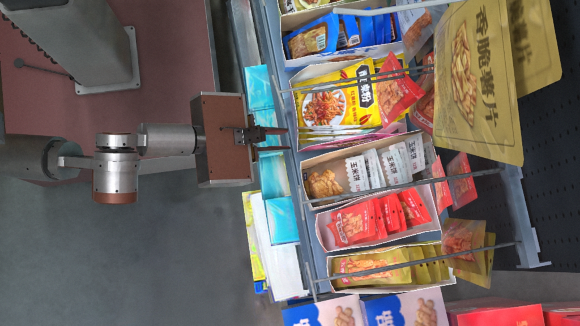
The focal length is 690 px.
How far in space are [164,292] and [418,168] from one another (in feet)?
3.79

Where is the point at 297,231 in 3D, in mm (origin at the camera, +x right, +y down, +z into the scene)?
(15, 139, 1397)

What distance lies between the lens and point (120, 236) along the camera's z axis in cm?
214.5

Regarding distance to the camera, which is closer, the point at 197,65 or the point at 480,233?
the point at 480,233

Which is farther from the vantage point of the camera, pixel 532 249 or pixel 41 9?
pixel 41 9

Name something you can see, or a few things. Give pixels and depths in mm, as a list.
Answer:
- white snack packet [393, 160]: 1259 mm
- hanging tan bag [459, 119]: 717 mm

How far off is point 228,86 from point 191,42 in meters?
0.32

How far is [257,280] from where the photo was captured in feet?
5.87

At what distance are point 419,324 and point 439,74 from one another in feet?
3.71

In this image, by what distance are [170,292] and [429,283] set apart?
114.9cm

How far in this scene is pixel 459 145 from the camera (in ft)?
2.48

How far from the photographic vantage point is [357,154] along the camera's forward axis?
130.4 centimetres

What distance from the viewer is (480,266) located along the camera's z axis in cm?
93.0

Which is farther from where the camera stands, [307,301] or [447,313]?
[307,301]

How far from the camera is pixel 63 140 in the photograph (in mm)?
1112

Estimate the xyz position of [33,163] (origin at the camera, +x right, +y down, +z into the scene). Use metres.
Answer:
(-0.397, 0.000, 1.073)

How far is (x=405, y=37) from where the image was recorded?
1118 millimetres

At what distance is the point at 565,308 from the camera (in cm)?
185.4
